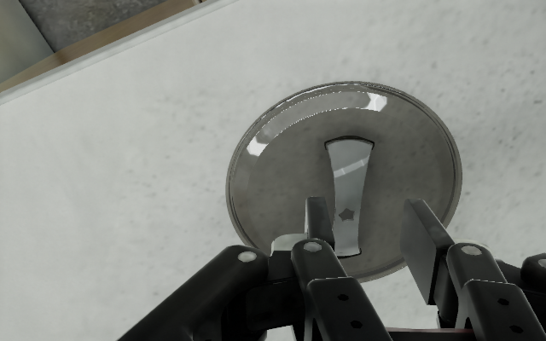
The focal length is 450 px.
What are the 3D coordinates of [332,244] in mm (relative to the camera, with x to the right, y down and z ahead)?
(18, 22, 136)

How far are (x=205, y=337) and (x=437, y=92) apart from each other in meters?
0.149

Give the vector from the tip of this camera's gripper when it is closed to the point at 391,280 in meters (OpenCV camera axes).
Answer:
(0.031, 0.042, 0.076)

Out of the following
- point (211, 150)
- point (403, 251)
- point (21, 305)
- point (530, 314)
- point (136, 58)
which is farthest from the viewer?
point (21, 305)

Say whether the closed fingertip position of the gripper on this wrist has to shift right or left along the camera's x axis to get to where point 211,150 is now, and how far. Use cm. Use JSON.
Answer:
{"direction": "left", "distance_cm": 6.3}

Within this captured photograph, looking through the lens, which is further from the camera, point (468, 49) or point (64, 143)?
point (64, 143)

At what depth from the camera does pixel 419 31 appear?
0.187 m

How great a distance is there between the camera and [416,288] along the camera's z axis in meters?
0.252

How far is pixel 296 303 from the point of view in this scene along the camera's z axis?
125mm

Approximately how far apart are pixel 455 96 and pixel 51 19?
1.064m

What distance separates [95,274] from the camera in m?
0.249

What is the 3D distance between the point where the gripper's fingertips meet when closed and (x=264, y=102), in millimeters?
68

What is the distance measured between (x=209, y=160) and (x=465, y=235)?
137 millimetres

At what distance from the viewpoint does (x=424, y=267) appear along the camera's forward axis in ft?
0.477

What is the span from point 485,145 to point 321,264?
0.132 m

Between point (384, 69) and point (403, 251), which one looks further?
point (384, 69)

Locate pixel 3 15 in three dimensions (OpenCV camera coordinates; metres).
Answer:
(-0.549, -0.316, 0.927)

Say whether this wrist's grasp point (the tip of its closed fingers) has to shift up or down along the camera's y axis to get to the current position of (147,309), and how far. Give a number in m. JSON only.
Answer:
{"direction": "down", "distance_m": 0.060}

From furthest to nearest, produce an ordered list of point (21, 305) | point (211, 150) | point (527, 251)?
point (21, 305)
point (527, 251)
point (211, 150)

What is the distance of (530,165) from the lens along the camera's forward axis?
0.216 m

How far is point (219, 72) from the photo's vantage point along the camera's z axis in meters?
0.195

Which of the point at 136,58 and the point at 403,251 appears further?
the point at 136,58

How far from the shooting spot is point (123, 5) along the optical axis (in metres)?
1.019

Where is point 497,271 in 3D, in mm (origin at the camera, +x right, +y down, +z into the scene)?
(57, 26, 116)

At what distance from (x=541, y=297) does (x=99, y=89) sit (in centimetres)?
18.0

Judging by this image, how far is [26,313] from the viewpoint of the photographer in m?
0.263

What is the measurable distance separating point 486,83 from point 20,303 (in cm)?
27.0
